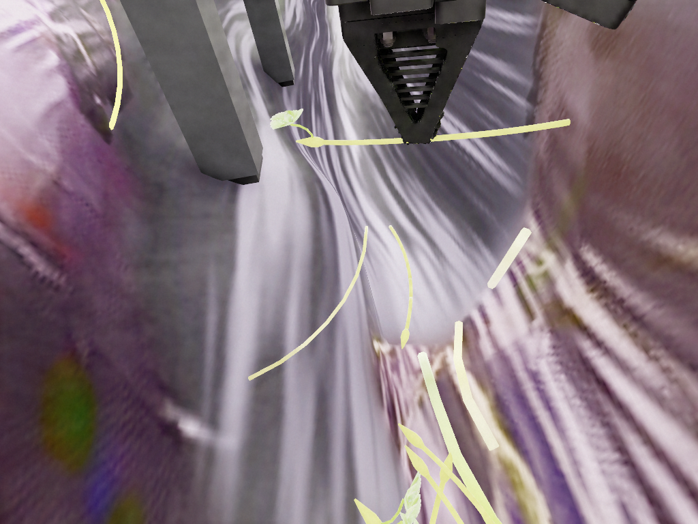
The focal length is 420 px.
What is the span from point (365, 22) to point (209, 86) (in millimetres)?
125

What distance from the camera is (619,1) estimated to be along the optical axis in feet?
0.550

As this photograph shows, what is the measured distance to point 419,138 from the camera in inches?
9.91

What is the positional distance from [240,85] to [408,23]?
0.528 feet

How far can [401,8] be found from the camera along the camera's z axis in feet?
0.557

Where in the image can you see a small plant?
[287,118]

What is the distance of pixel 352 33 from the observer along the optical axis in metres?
0.202

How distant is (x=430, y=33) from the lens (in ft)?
0.646

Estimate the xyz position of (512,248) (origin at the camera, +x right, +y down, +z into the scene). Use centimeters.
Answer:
(11.9, -1.0, 30.1)

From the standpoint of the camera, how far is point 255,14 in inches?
22.75

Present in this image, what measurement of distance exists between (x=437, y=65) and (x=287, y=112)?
0.111 meters

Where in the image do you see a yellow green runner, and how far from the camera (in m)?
[422, 471], 0.255 m

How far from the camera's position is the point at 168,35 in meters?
0.251

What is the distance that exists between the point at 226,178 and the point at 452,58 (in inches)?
7.46

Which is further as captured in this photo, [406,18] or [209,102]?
[209,102]

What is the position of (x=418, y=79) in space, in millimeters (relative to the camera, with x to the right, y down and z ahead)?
(38, -99, 226)

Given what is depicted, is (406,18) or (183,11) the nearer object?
(406,18)

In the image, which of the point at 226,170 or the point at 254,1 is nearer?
the point at 226,170

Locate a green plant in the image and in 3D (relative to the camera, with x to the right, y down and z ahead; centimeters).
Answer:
(414,496), at (3.6, 13.1, 23.3)

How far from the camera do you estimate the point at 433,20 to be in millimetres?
191
